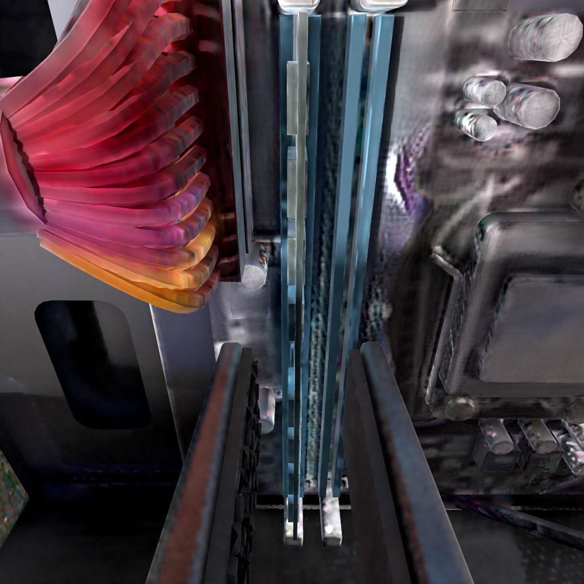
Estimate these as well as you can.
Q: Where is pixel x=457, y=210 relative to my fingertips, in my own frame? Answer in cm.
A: Right: 3.5 centimeters; up: 3.0 centimeters; forward: 2.6 centimeters.
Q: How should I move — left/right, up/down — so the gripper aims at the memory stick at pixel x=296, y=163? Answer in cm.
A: Left: 0.1 centimeters; up: 4.6 centimeters.
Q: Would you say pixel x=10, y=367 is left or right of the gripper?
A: Left.
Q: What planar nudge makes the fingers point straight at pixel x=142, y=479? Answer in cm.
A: Left: 6.0 centimeters; down: 8.2 centimeters.
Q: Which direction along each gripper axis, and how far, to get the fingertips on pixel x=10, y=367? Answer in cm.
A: Left: 9.1 centimeters; down: 2.5 centimeters; forward: 3.5 centimeters.
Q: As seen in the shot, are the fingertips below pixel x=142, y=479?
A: No.
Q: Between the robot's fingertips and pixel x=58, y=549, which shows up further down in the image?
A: Pixel x=58, y=549.
